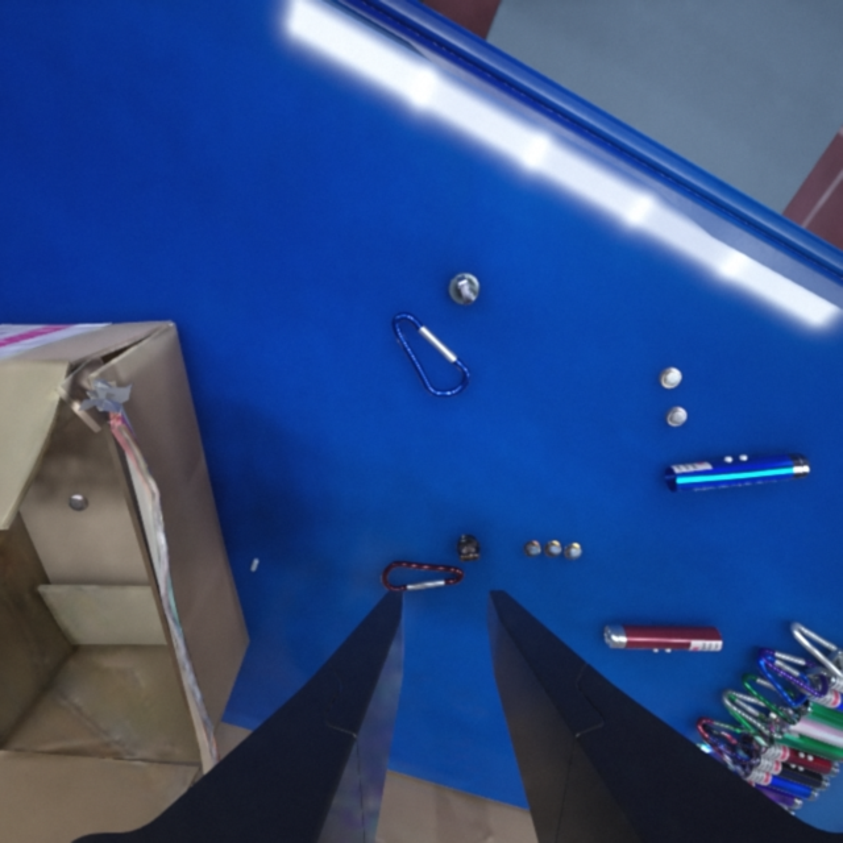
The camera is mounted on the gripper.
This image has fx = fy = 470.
What do the fingertips have to move, sideways, up/down and forward/back, to reach the red laser pointer located at (639, 634)? 4.6 inches right; 4.9 inches down; 4.3 inches forward
The green cylinder located at (821, 710) right of the gripper? yes
Which one, up or down in the camera frame, makes the tool point straight at the green cylinder located at (821, 710)? down
Quick one: lateral offset from the jaws to the blue laser pointer located at (754, 472)? 5.9 inches right
What is the lateral distance, with direction, from the gripper tips to the blue carabiner clip located at (408, 351)? 0.5 inches left
